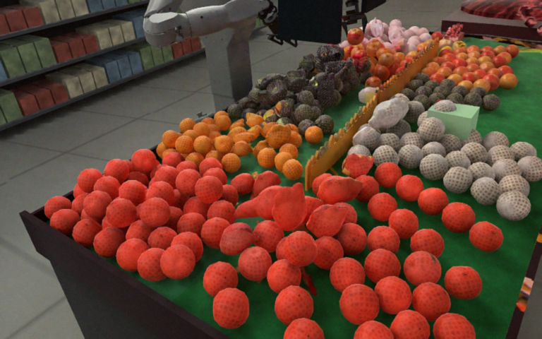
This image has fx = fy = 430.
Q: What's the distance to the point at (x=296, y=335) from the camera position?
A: About 2.8 feet.
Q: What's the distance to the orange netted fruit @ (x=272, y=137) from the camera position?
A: About 5.1 feet.
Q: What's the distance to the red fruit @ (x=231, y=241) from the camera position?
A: About 3.5 feet.
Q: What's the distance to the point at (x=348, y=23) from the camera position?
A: About 6.7 feet.
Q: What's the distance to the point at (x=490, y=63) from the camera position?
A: About 6.9 feet.
